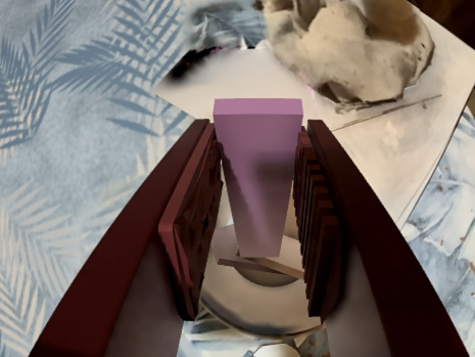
### How distant is the white tile shard at 273,356 from the gripper fingertips? Answer in cm. Number only.
24.1

